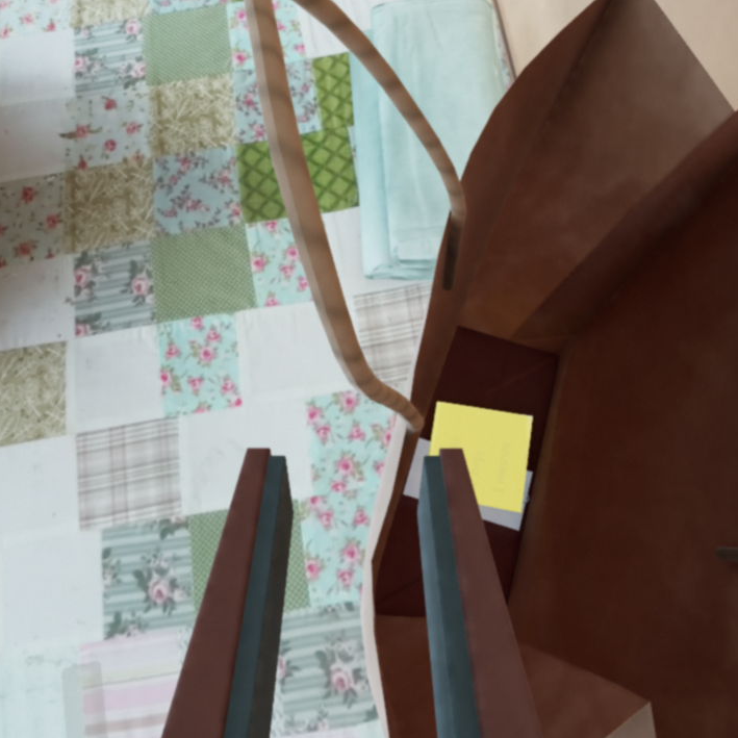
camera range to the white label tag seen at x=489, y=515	42.6 centimetres.
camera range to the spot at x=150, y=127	52.7 centimetres.
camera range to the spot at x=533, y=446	44.1 centimetres.
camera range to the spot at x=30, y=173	51.9 centimetres.
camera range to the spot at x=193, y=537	43.5 centimetres.
